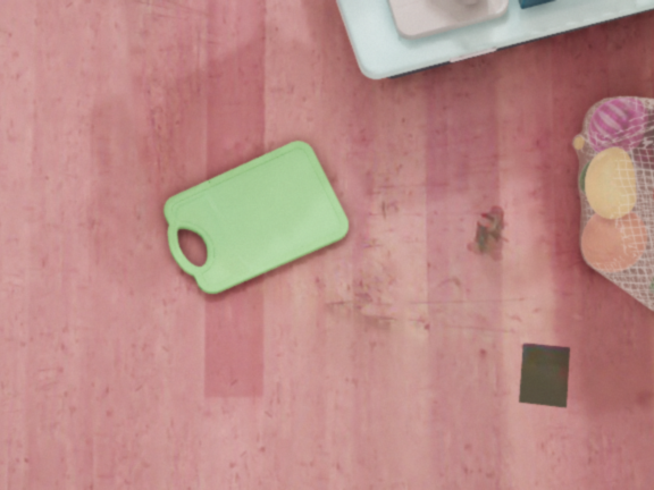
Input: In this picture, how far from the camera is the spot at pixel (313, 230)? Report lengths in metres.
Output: 2.44 m
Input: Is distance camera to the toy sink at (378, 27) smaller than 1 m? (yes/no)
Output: no
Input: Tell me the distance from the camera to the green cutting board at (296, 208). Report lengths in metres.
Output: 2.44 m
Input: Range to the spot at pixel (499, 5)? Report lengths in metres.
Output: 2.38 m
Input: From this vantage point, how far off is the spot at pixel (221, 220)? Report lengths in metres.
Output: 2.44 m
